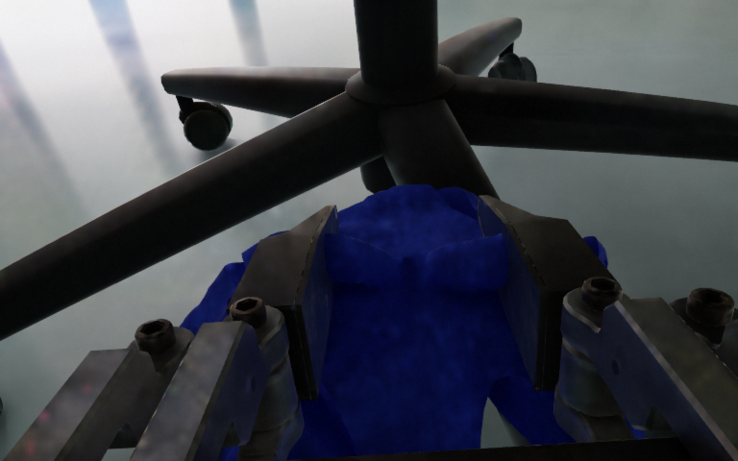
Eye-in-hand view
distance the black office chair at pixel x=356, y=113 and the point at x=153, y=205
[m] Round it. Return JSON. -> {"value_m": 0.13}
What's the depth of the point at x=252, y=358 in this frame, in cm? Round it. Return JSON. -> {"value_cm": 7}
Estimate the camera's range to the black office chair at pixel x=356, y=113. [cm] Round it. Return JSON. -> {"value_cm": 32}
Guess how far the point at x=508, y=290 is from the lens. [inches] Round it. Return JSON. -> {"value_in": 4}
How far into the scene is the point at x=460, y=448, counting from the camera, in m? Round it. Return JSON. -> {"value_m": 0.11}
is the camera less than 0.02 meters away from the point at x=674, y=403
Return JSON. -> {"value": false}
